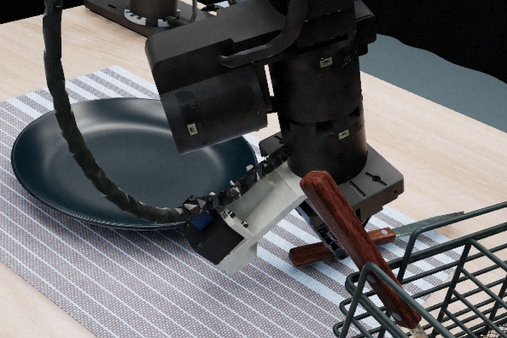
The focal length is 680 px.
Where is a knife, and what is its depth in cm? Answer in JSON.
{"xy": [329, 206], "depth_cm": 31.5}
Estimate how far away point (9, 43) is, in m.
0.807
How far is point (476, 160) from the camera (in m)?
0.734
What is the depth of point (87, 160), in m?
0.372
